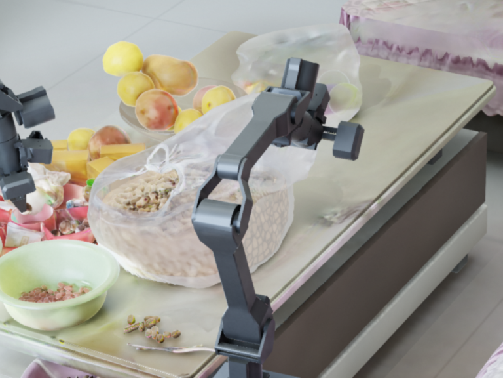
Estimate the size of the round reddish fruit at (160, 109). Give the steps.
Real size ≈ 9.1 cm
Opposite edges: (134, 109), (178, 109)
Size in pixels = 178 - 134 = 44 px
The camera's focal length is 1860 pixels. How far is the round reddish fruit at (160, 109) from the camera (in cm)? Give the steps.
Depth = focal length × real size / size in pixels = 1860 × 9.1 / 44 = 384.7 cm
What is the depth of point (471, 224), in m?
4.253
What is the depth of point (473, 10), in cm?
465.6
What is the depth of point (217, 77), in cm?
426.4
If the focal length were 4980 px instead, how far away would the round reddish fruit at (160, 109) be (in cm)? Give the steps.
Depth = focal length × real size / size in pixels = 4980 × 9.1 / 44 = 1030.0 cm
